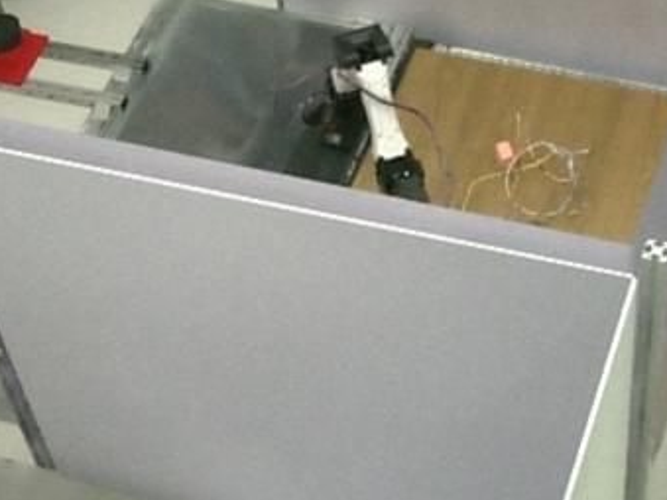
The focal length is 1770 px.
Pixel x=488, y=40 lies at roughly 3.82 m from the camera.
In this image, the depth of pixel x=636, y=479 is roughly 2.65 m.
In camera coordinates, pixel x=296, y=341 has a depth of 2.59 m.
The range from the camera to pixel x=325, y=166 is 3.62 m.
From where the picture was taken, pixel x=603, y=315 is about 2.30 m away.
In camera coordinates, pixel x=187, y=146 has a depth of 3.70 m.
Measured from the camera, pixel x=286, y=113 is 3.73 m away.
